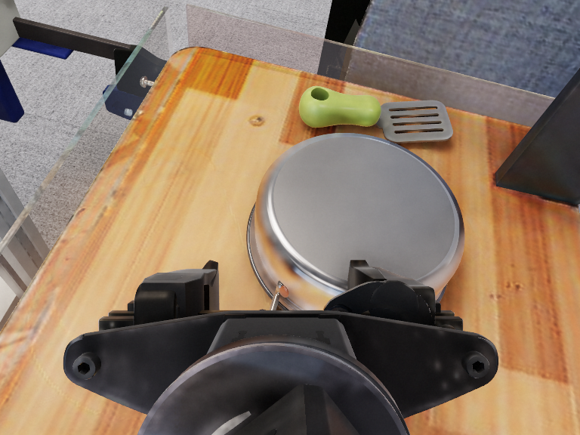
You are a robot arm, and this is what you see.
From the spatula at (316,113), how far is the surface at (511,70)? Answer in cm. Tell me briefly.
Around 14.6 centimeters.
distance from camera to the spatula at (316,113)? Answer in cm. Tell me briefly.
Somewhere near 25.1 centimeters.
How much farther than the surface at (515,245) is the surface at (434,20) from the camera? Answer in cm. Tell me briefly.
It's 5.3 centimeters farther away.
